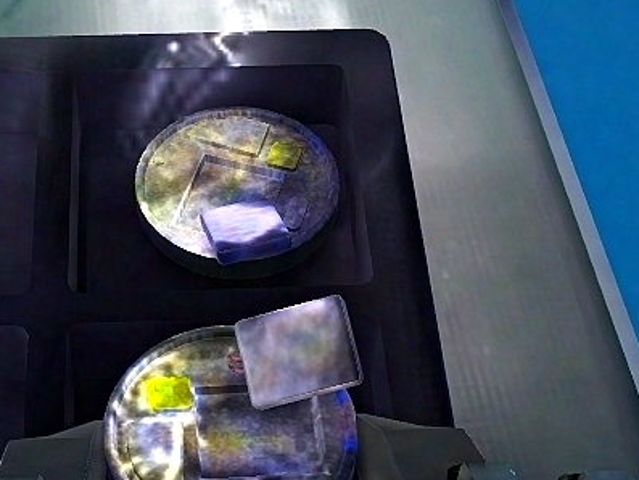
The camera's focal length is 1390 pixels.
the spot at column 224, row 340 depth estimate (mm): 242
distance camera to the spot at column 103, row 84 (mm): 296
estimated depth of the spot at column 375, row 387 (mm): 263
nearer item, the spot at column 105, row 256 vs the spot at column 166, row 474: spot at column 166, row 474
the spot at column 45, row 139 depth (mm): 279
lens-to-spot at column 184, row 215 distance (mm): 285
